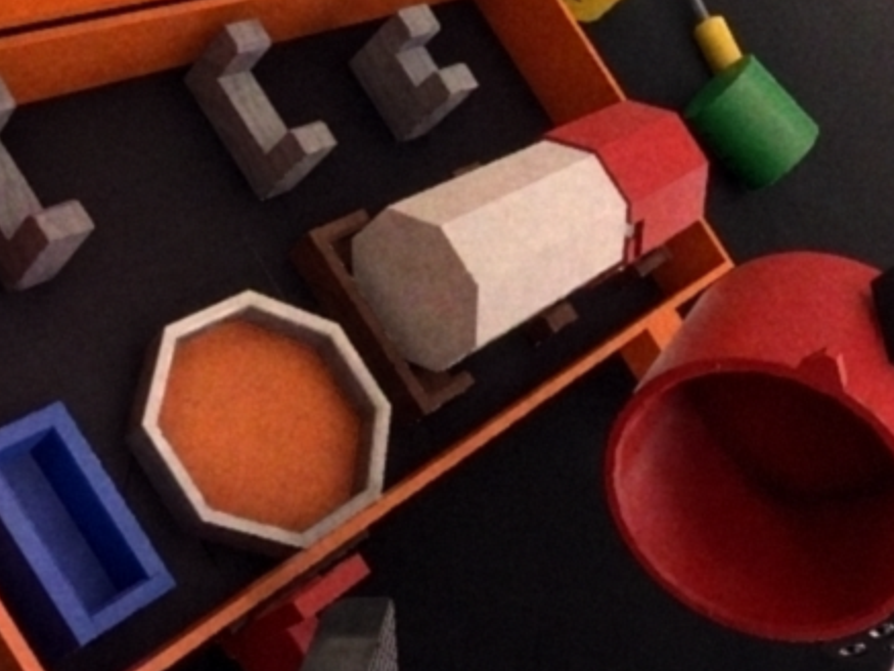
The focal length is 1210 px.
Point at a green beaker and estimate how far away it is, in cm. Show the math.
Pixel: (739, 136)
Edges: (716, 155), (785, 93)
Apparent span = sqrt((785 - 716)**2 + (155 - 93)**2) = 93 px
Real span ~ 3.9 cm
Distance from the camera = focal length * real span / apparent span = 1210 * 3.9 / 93 = 50.7 cm
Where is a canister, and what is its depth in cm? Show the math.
Pixel: (430, 281)
Edges: (451, 180), (533, 314)
Apparent span = sqrt((533 - 451)**2 + (314 - 180)**2) = 157 px
Real span ~ 4.6 cm
Distance from the camera = focal length * real span / apparent span = 1210 * 4.6 / 157 = 35.5 cm
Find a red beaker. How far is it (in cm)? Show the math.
Pixel: (770, 508)
Edges: (691, 607), (881, 338)
Apparent span = sqrt((881 - 691)**2 + (607 - 338)**2) = 329 px
Real span ~ 5.9 cm
Distance from the camera = focal length * real span / apparent span = 1210 * 5.9 / 329 = 21.7 cm
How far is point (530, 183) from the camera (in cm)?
35.8
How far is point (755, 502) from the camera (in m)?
0.240
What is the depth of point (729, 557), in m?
0.225
